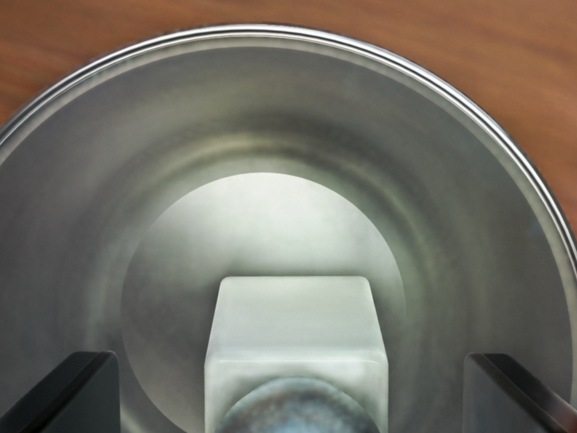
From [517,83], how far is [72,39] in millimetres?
107

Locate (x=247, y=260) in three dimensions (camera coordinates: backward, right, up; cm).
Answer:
(-16.1, -1.0, -1.1)

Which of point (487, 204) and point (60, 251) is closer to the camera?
point (487, 204)

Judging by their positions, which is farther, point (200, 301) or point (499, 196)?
point (200, 301)

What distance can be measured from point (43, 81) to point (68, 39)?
1.2cm

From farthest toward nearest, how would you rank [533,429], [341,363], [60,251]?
[60,251] → [341,363] → [533,429]

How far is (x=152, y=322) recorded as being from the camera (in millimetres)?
163

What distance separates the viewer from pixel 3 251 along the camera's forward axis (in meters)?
0.131

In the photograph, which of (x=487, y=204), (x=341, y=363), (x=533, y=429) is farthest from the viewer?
(x=487, y=204)

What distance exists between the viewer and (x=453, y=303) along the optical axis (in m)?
0.159

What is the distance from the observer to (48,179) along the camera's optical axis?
131 mm

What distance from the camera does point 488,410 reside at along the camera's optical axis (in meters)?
0.089

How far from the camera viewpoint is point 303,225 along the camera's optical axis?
0.161 meters

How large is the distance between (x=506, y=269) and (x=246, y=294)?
0.053m

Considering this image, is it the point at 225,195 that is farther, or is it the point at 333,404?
the point at 225,195

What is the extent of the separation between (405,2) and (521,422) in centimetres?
11.1

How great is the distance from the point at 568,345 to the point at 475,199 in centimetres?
3.2

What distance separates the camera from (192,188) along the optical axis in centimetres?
16.1

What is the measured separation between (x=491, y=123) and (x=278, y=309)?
0.052 meters

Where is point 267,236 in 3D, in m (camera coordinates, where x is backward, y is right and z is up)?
(-0.161, -0.005, -0.005)

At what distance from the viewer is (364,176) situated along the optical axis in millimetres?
159

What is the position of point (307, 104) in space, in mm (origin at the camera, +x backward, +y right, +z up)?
(-141, 4, 24)

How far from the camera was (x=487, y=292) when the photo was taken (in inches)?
5.68
